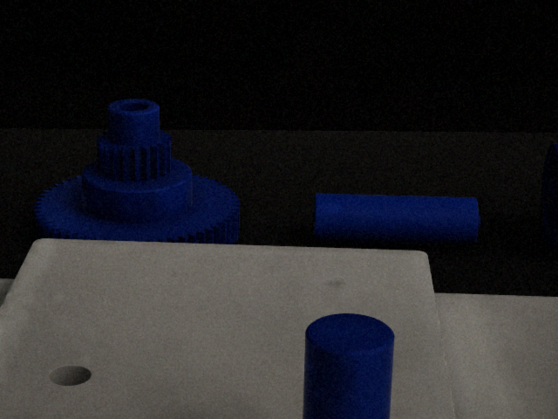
- Which sits further from the lens, the thin blue rod seen at (394, 217) or the blue cylinder peg seen at (340, 351)?
- The thin blue rod.
- How far away does the surface at (51, 154) sit from the point where this was shot in mm?
- 489 millimetres.
- How far does the camera sit from the surface at (384, 138) in mm?
- 514 millimetres.
- From this vantage point, how far off is the surface at (525, 152) in mm?
- 503 millimetres.
- Which is more close to camera, the surface at (22, 137) or the surface at (453, 375)?
- The surface at (453, 375).
- Please tell me the depth of the surface at (268, 264) as seen from the camera. Answer in mm.
- 355 millimetres.
